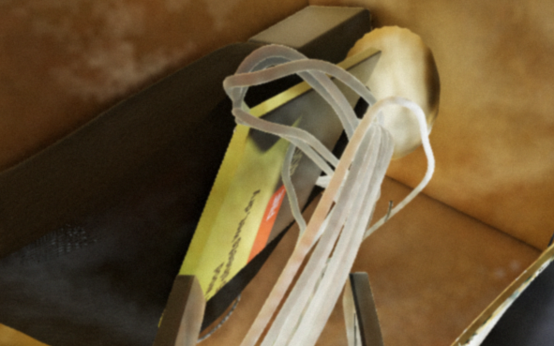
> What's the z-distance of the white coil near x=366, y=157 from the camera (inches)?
about 3.8 in
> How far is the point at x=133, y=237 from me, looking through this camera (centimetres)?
about 11.5 cm
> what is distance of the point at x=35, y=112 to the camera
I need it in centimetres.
about 19.0 cm
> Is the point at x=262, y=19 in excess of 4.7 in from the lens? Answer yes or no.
yes
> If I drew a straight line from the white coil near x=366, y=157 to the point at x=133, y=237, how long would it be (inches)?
about 3.5 in
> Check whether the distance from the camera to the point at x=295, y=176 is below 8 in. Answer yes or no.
yes
